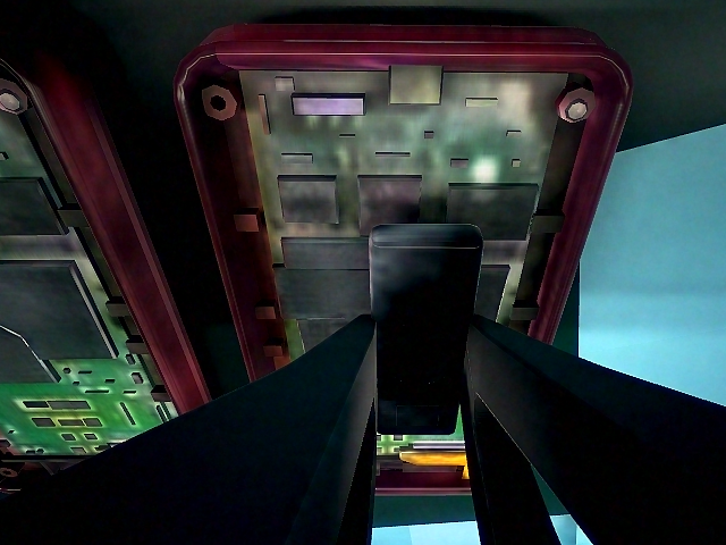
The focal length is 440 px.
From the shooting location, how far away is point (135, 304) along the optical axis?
0.077 m

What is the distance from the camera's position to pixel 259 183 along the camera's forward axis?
0.067 meters

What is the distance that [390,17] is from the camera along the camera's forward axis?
0.062m

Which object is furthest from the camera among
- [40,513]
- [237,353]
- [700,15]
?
[237,353]

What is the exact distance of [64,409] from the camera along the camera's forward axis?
0.101 meters

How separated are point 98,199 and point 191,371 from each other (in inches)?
1.72

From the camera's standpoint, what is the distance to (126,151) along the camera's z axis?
7.6cm

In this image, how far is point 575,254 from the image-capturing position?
6.7cm

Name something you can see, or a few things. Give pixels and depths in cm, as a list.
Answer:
- black rectangular block [420, 317]: 6.7 cm

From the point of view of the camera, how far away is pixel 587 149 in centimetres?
6.0

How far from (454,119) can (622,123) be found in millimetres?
21

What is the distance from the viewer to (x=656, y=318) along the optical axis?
9.2 cm

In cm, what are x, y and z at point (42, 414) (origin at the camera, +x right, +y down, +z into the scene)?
(-7.1, 3.2, 10.3)

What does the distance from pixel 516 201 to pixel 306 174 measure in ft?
0.103

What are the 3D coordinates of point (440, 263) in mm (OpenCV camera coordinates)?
(11, -1, 61)

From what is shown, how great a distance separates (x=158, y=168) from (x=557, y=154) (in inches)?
2.56

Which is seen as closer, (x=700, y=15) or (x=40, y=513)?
(x=40, y=513)

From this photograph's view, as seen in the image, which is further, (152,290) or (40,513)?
(152,290)
